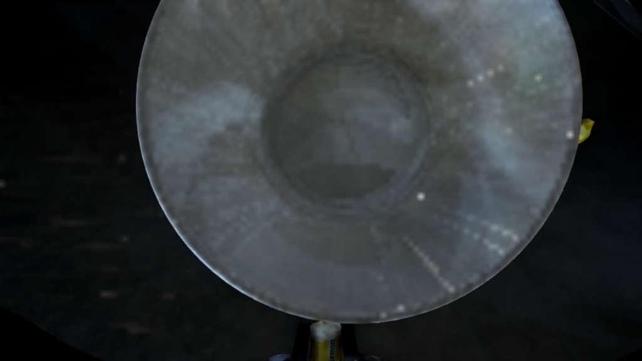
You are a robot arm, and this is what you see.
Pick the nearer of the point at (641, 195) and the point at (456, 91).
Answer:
the point at (456, 91)
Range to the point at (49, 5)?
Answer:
18.1 centimetres
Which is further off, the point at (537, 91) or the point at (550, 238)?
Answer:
the point at (550, 238)
